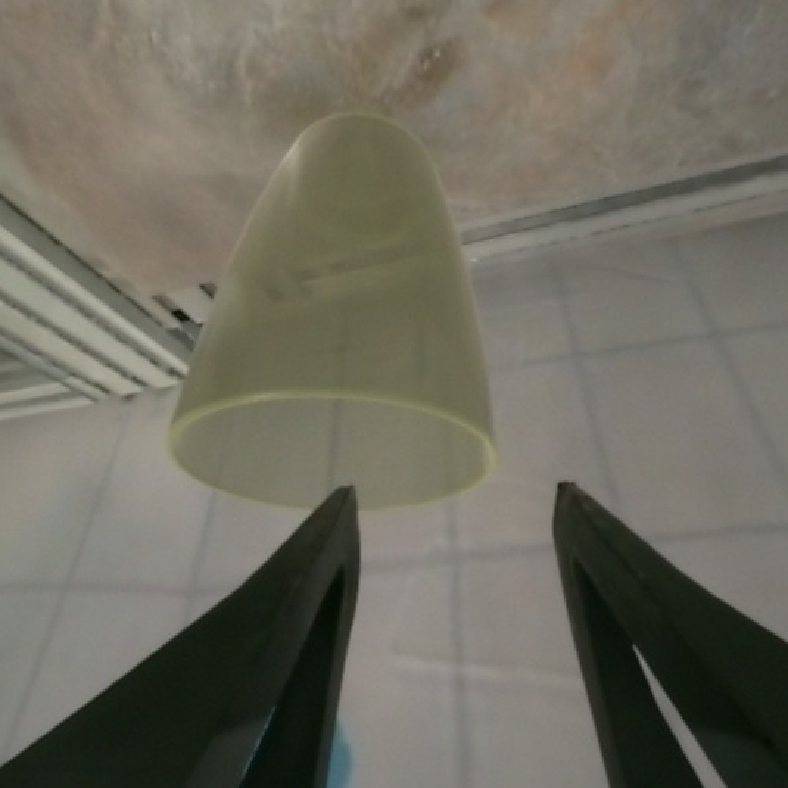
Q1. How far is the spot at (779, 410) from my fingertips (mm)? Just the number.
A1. 177

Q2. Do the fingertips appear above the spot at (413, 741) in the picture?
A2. yes

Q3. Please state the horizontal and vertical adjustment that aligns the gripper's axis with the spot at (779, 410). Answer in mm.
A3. 145 right, then 34 down

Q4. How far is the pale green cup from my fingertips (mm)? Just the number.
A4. 48

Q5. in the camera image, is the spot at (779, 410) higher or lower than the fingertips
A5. higher

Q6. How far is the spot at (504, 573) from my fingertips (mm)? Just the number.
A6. 115

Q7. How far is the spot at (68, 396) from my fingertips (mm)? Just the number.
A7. 323

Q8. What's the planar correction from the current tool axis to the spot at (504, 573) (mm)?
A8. 28 right, then 95 down

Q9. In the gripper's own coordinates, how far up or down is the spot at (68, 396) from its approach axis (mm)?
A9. 90 down

